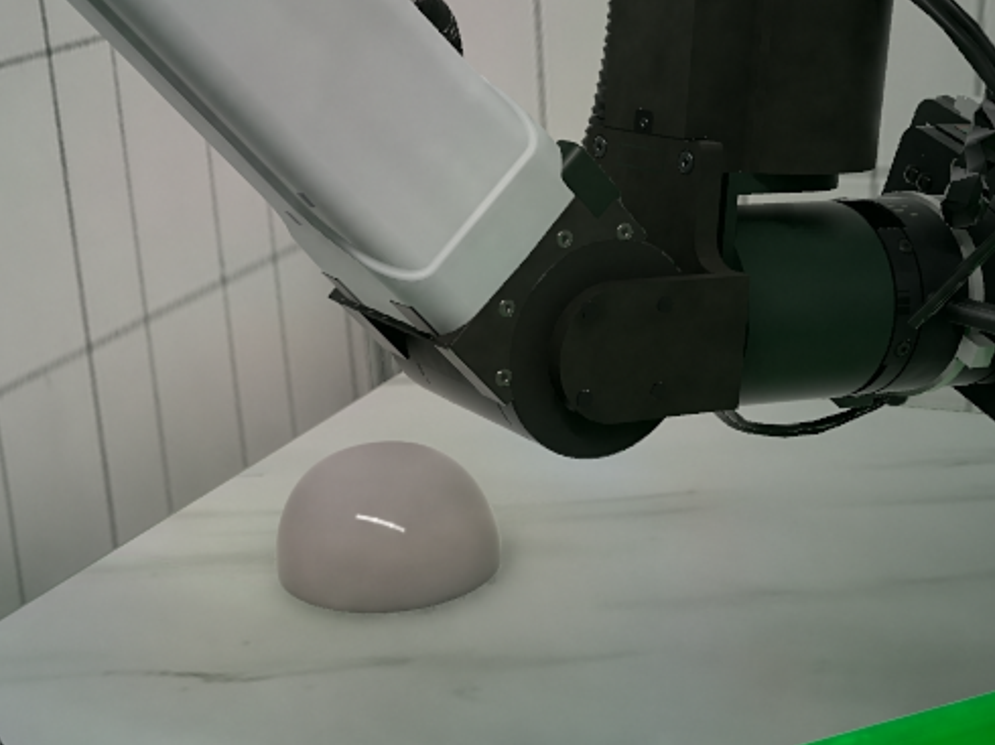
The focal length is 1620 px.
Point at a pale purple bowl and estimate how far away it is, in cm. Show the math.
Position in the image: (413, 530)
Endpoints: (278, 526), (497, 526)
Span in pixels = 497 − 278 = 219 px
Physical span ≈ 10.8 cm
Distance = focal length × physical span ÷ span in pixels = 1620 × 10.8 ÷ 219 = 79.9 cm
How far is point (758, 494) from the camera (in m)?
0.856
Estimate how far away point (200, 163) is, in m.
0.990
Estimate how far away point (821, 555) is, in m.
0.778
